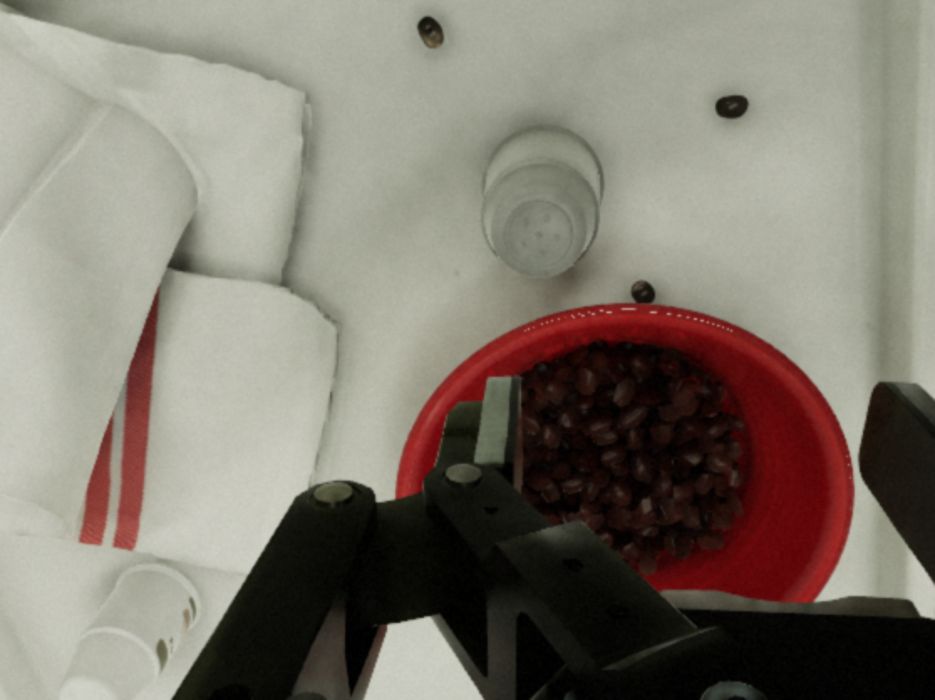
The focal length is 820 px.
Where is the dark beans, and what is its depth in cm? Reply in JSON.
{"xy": [634, 446], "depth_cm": 32.6}
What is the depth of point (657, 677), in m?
0.07
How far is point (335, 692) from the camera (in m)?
0.10
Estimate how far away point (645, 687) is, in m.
0.07
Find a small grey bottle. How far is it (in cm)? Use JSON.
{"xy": [553, 223], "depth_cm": 23.6}
